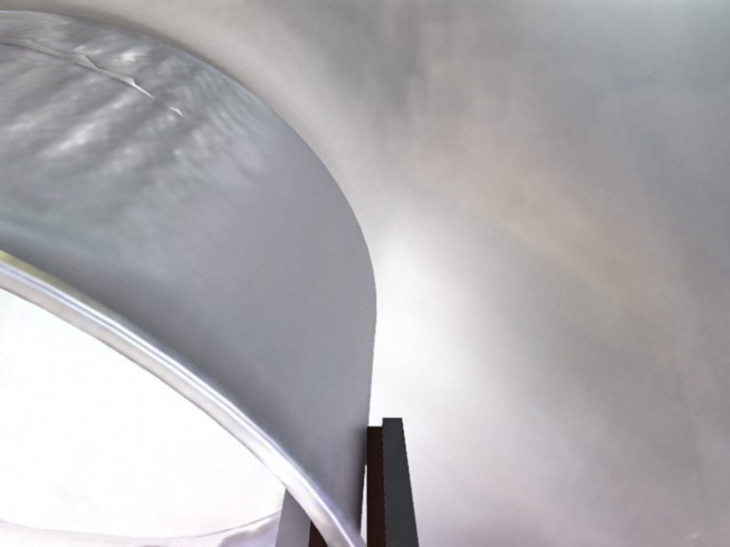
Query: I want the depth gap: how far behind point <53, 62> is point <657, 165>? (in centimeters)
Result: Compared with point <53, 62>, point <657, 165> is farther from the lens by 6.1 cm.
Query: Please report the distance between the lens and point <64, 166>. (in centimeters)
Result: Point <64, 166> sits 8.5 cm from the camera.
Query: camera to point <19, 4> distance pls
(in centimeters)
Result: The camera's distance to point <19, 4> comes out to 14.6 cm.
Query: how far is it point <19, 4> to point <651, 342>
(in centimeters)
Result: The 3D distance between point <19, 4> and point <651, 342> comes to 19.1 cm.
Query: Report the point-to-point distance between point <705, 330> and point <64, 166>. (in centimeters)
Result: The distance from point <705, 330> to point <64, 166> is 18.5 cm.
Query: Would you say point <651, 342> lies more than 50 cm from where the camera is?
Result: No.
